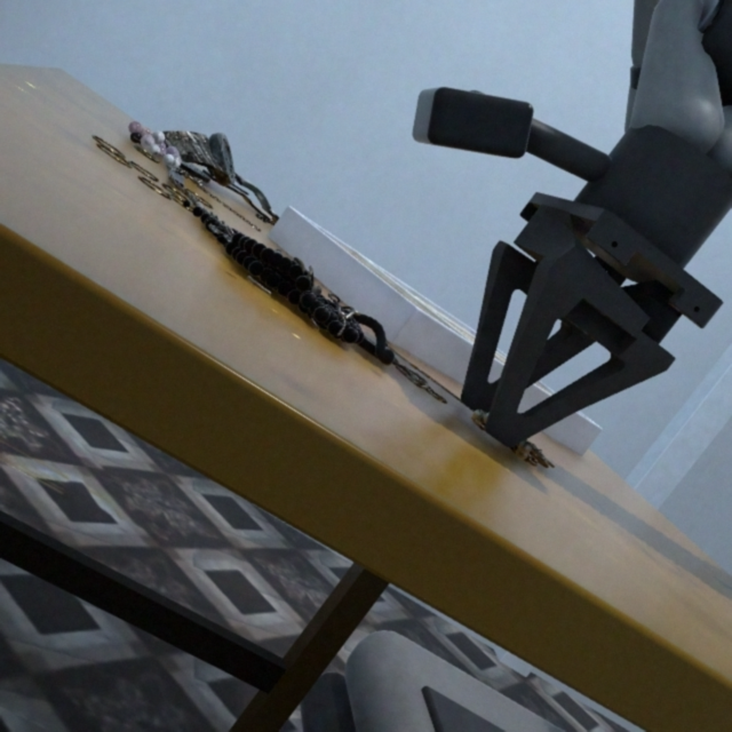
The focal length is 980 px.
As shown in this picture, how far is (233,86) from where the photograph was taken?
162.5 centimetres

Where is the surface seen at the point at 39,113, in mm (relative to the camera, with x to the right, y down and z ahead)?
(-149, -115, 448)

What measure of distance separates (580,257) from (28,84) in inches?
12.77

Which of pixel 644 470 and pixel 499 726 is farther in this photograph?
pixel 644 470

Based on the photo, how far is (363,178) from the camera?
1695mm

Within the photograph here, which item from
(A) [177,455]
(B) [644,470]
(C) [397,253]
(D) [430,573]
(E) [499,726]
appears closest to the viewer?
(A) [177,455]

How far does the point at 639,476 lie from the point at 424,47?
0.889 metres

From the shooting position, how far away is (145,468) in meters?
1.634

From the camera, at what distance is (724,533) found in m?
1.980

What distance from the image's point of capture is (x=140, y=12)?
1.575 meters

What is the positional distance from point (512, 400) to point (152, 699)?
78.3 cm

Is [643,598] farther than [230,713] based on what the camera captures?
No

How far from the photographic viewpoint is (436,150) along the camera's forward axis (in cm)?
170.0

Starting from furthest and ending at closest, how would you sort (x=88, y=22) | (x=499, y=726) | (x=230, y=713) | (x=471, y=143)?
(x=88, y=22)
(x=230, y=713)
(x=499, y=726)
(x=471, y=143)

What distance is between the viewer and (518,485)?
37.3 centimetres

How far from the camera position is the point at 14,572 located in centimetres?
110.3

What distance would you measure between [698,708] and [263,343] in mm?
170

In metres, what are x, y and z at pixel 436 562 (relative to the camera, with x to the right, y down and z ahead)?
(0.019, 0.053, 0.264)

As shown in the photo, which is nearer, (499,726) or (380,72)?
(499,726)

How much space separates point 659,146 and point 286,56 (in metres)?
1.313

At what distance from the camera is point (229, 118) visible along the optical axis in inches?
64.45

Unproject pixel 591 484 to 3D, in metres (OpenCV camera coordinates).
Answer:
(0.129, 0.068, 0.561)

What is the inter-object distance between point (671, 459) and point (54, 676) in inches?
49.75
